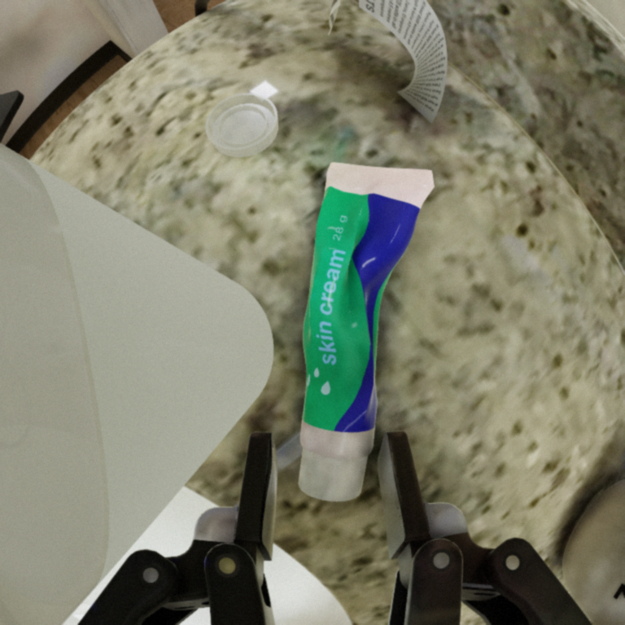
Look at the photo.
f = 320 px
The vector from the green tube at pixel 358,248 to the spot at pixel 482,459 has a length of ten centimetres.
The camera depth at the spot at pixel 497,508 is eleven centimetres.
The range from the camera to the green tube at pixel 358,248 is ten centimetres.
The actual distance between the spot at pixel 497,508 and the spot at pixel 291,446 is close to ten centimetres.
